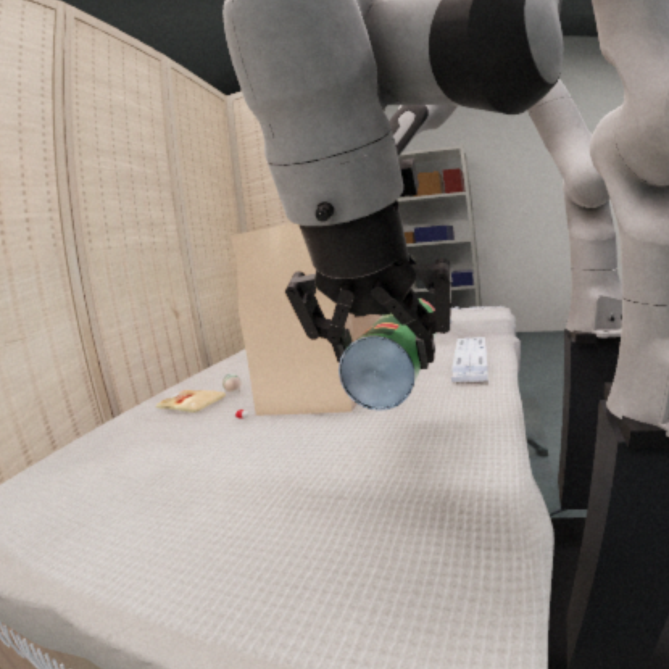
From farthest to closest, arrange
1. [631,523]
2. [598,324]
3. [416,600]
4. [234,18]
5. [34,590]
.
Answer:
[598,324], [631,523], [34,590], [416,600], [234,18]

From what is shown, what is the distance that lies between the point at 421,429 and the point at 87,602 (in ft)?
1.40

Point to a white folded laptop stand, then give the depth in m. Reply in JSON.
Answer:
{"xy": [476, 355], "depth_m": 0.801}

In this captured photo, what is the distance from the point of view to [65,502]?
46.1 cm

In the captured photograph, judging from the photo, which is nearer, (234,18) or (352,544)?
(234,18)

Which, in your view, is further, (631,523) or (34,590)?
(631,523)

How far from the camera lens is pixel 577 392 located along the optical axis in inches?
35.17

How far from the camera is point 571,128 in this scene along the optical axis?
0.79 metres

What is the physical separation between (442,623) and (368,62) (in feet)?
1.16

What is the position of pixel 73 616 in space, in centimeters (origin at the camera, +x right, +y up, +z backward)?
(-21.6, -21.8, -26.6)

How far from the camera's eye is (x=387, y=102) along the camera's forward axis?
0.957 ft

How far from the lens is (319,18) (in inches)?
8.25

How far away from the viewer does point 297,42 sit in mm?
215

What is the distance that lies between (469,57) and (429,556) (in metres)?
0.34

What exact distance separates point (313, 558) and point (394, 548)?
6.6cm

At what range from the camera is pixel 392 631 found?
23.8 centimetres

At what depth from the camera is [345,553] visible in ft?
1.07

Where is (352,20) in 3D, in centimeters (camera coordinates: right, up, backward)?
(0.9, 18.7, -22.1)
